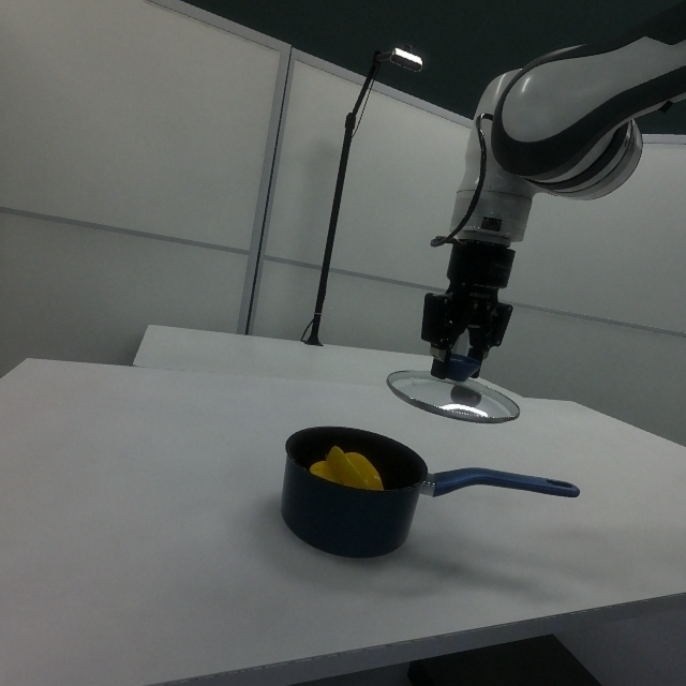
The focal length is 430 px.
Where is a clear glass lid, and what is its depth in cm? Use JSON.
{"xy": [455, 389], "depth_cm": 52.7}
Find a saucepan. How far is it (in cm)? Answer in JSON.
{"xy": [358, 523], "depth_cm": 44.8}
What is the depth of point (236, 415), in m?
0.811
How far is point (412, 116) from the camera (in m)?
1.767
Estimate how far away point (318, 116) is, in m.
1.621
